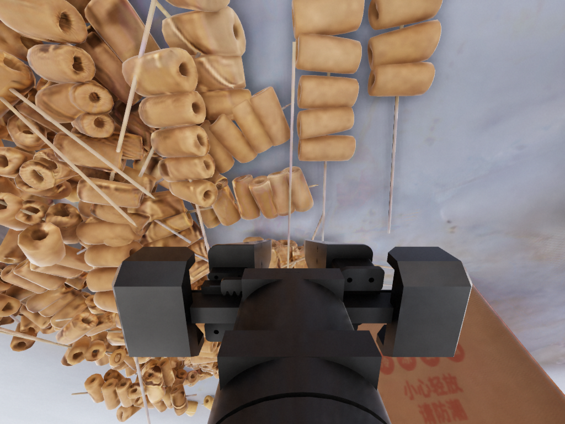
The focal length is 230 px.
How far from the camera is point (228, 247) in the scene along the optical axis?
0.140 meters

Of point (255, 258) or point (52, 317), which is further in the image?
point (52, 317)

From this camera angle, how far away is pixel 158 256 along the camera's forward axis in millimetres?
123

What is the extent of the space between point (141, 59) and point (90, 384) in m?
0.408

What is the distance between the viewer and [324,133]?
16.8 cm

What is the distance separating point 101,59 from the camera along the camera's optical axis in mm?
141

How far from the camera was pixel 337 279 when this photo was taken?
10.6 cm

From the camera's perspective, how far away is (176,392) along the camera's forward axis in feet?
1.143

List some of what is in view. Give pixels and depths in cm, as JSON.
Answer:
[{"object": "skewer", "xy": [291, 146], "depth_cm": 17.2}]

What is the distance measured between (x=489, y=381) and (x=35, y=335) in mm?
549

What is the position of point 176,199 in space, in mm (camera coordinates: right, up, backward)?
(-90, 11, -194)

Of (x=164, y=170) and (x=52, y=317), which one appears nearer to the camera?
(x=164, y=170)

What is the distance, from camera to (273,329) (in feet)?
0.255

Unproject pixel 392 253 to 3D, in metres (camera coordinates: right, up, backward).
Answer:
(0.061, -0.023, -0.126)

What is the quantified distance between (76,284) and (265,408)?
319 mm

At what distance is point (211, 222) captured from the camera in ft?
0.730

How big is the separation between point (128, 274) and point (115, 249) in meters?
0.086

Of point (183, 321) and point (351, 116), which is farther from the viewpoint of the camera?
point (351, 116)
